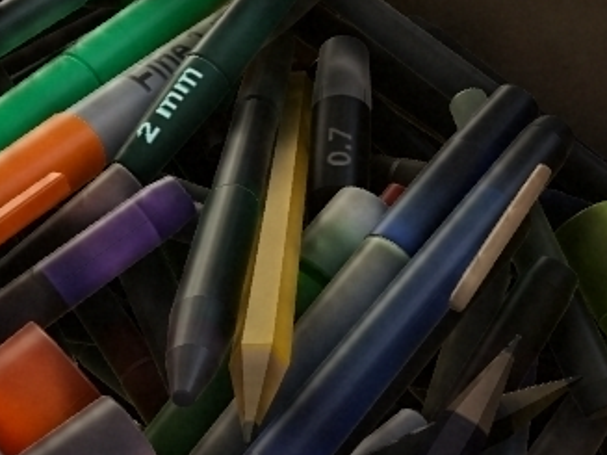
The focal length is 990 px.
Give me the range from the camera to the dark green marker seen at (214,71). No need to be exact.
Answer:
About 18 centimetres.
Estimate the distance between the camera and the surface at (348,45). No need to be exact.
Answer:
Around 20 centimetres.
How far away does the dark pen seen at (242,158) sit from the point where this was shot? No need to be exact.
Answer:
Roughly 17 centimetres from the viewpoint.
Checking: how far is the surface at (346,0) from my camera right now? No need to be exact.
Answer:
That's 20 centimetres.
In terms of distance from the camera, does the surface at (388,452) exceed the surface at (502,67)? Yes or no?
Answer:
no
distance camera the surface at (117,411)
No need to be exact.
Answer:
Close to 13 centimetres.
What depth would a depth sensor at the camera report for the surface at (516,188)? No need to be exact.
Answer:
Depth: 15 centimetres.
